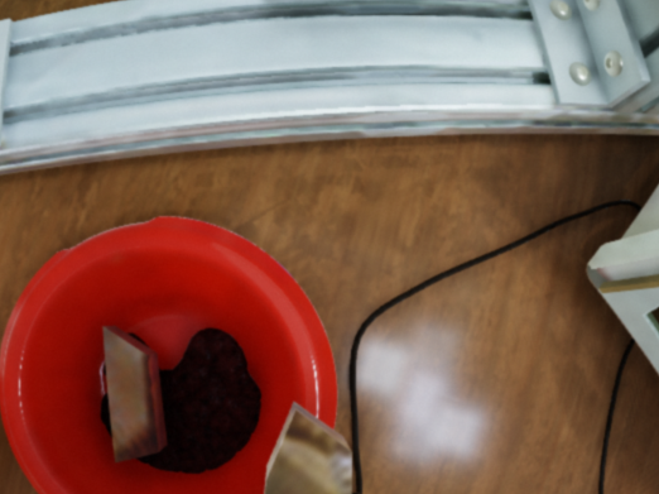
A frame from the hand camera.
Please determine how far apart the reddish-brown block @ <133, 441> and the spot at pixel <373, 306> are.
a. 13 cm b. 21 cm
a
Camera distance of the reddish-brown block @ <133, 441>?
a. 21 cm b. 4 cm c. 7 cm d. 12 cm
a
Camera-to-spot at pixel <29, 34> range?
a. 22 cm b. 35 cm
a
Depth of the spot at pixel <431, 402> from the viewer?
a. 13 cm b. 26 cm
b
Camera-wise, the spot at pixel <306, 439> or the spot at pixel <499, 125>, which is closer?
a. the spot at pixel <499, 125> b. the spot at pixel <306, 439>
b
